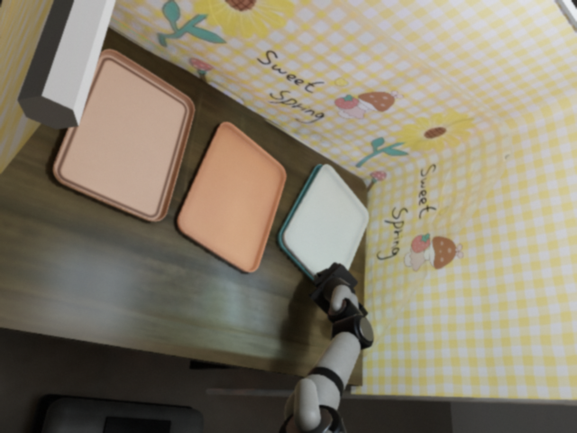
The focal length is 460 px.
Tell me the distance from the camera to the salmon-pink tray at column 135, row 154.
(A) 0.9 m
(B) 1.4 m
(A)
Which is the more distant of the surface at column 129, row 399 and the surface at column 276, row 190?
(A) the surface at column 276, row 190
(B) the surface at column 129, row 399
(B)
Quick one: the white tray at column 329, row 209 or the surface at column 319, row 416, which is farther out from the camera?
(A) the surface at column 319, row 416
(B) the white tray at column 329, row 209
(B)
